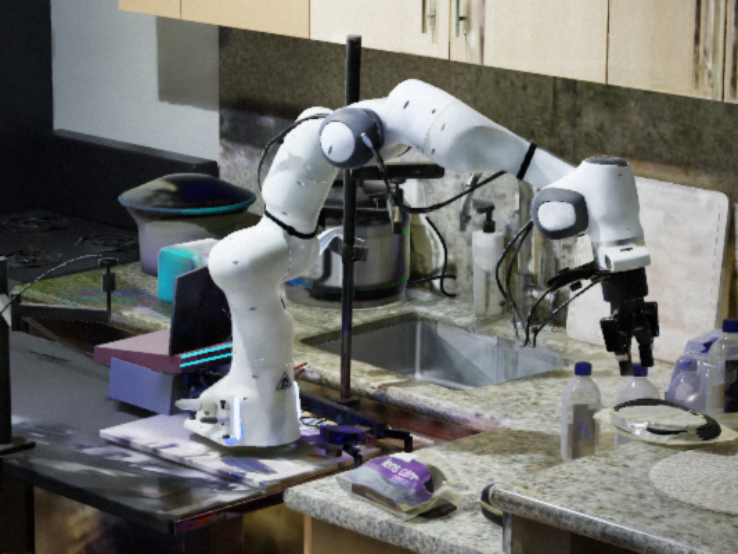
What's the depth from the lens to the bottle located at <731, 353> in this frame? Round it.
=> 4.3 metres
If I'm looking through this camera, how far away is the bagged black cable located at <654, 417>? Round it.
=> 4.3 metres
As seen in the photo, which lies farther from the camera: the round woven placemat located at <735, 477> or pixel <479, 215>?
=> pixel <479, 215>
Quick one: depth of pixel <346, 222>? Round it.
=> 4.9 metres
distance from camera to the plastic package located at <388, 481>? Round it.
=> 4.3 metres
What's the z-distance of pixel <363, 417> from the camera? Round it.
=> 4.8 metres
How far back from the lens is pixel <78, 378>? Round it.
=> 5.2 metres
